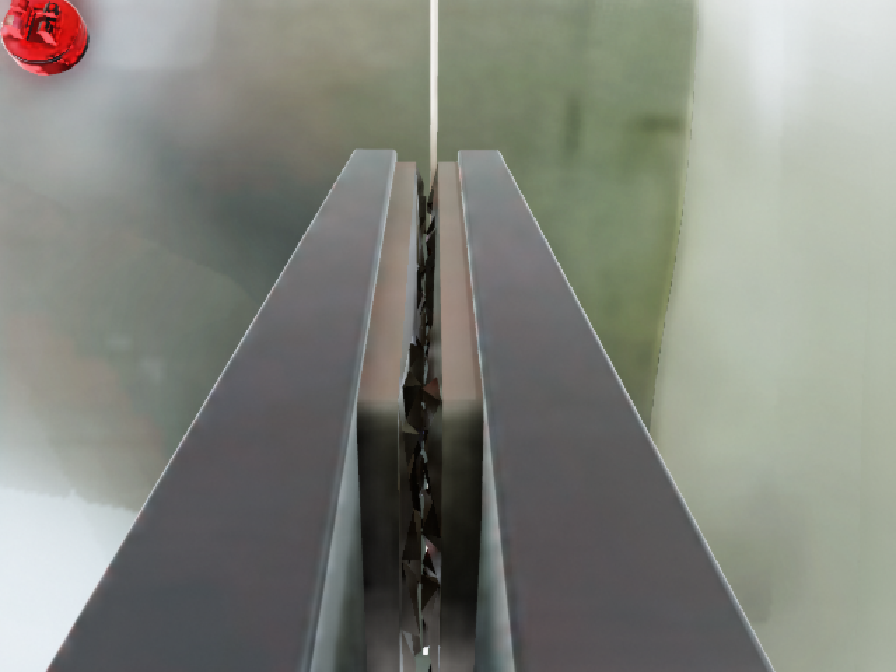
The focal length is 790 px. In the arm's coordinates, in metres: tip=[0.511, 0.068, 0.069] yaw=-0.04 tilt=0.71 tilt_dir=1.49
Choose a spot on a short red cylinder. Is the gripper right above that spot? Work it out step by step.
Short red cylinder: pixel (66, 39)
Spot straight below the gripper: (416, 360)
Error right in the picture ~ -0.058 m
Error up in the picture ~ 0.053 m
Picture right, in the arm's axes = (cos(yaw), sin(yaw)) = (cos(-0.04), sin(-0.04)) = (0.999, -0.040)
Picture up, in the arm's axes = (-sin(yaw), cos(yaw)) = (0.040, 0.999)
Move = error right * picture right + error up * picture up = -0.058 * (0.999, -0.040) + 0.053 * (0.040, 0.999) = (-0.056, 0.055) m
Goal = tip + move = (0.511, 0.068) + (-0.056, 0.055) = (0.455, 0.123) m
Length of the move = sqrt((-0.056)**2 + 0.055**2) = 0.078 m
Lined up (within 0.02 m)? 0.078 >= 0.02, so no
